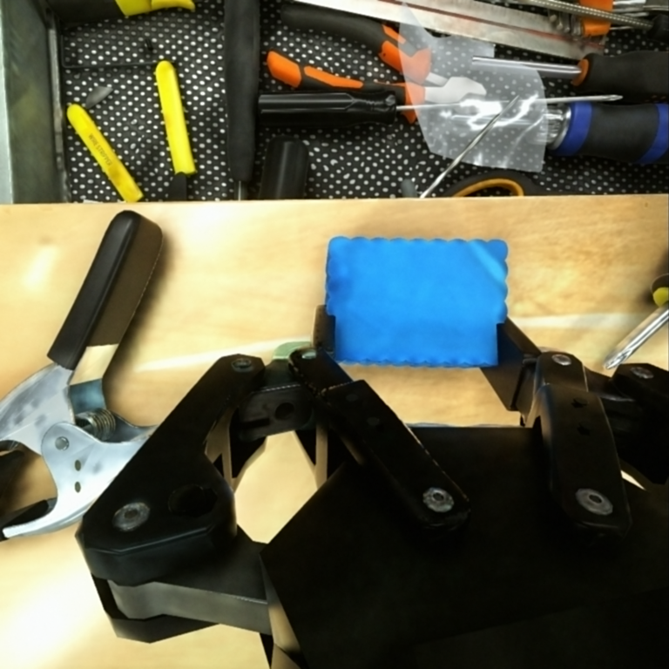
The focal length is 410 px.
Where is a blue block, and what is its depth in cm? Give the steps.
Location: (407, 289)
Edge pixels: (325, 300), (505, 304)
Apparent span = √((505 − 325)² + (304 − 300)²) = 180 px
Physical span ≈ 6.3 cm
Depth = focal length × physical span / apparent span = 410 × 6.3 / 180 = 14.3 cm
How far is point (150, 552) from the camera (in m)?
0.062
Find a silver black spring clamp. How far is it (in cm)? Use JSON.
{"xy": [75, 459], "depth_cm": 15.5}
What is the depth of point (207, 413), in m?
0.089
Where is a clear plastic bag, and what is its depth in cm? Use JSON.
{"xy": [442, 71], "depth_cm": 27.0}
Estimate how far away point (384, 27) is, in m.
0.273
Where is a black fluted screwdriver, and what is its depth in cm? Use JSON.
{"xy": [292, 103], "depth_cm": 27.0}
